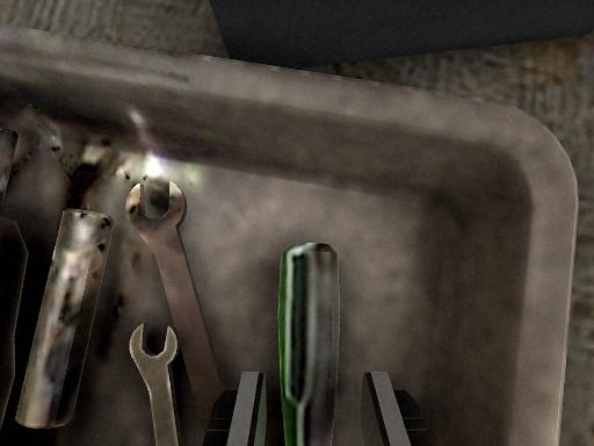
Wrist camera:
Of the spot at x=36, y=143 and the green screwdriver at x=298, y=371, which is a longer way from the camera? the spot at x=36, y=143
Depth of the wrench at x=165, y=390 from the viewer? 146 millimeters
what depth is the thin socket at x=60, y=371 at 141 millimeters
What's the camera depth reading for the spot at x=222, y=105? 144 millimeters
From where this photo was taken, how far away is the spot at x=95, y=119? 161 millimeters
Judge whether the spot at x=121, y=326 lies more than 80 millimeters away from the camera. yes
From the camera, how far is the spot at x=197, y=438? 151 millimeters
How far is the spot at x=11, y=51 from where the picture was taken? 147 millimeters
